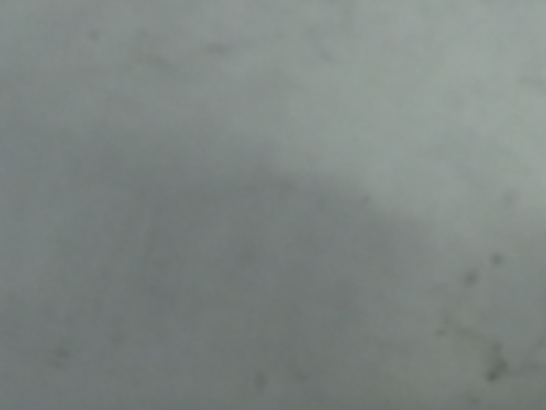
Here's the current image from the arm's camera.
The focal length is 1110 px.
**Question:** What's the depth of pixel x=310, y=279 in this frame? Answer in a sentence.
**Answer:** Measured from the camera, pixel x=310, y=279 is 6.7 in away.

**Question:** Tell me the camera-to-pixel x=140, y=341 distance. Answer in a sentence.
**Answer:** Measured from the camera, pixel x=140, y=341 is 6.9 in away.

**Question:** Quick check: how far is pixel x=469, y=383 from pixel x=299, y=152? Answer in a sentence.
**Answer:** From pixel x=469, y=383 to pixel x=299, y=152 it is 1.8 in.

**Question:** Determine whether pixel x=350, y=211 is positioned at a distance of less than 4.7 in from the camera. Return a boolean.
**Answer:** False

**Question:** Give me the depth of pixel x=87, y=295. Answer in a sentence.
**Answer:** Pixel x=87, y=295 appears at a camera distance of 6.9 in.

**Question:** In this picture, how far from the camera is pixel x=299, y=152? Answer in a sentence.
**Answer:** The camera sees pixel x=299, y=152 at a depth of 6.6 in.

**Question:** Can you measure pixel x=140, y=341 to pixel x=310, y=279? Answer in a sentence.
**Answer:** As the crow flies, pixel x=140, y=341 to pixel x=310, y=279 is 1.1 in.

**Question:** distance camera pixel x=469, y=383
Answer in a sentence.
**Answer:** The z-distance from the camera to pixel x=469, y=383 is 6.7 in.

